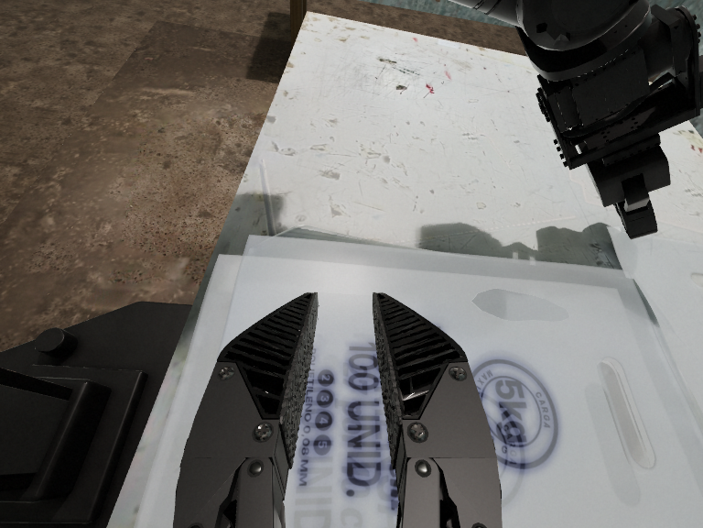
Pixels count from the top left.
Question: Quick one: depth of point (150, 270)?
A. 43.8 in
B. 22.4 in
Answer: A

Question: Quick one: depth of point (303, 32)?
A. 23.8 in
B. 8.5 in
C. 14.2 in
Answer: A

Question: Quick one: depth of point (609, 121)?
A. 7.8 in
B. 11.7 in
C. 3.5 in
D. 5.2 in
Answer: B

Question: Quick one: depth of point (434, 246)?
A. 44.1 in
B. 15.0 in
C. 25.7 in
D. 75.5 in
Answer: B

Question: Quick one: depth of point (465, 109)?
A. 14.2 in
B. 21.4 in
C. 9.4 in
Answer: B

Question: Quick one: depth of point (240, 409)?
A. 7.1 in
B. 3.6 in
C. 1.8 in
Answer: B

